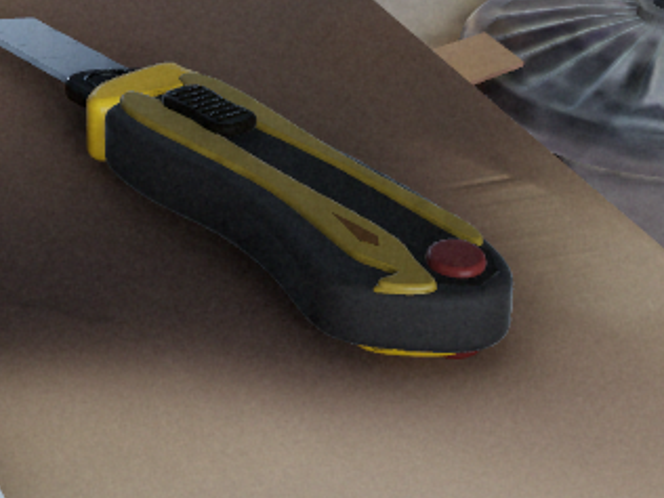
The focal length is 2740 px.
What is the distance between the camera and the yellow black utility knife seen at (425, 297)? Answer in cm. 58.4 cm
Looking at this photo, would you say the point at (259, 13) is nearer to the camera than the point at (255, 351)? no
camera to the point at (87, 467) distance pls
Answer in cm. 55.0 cm
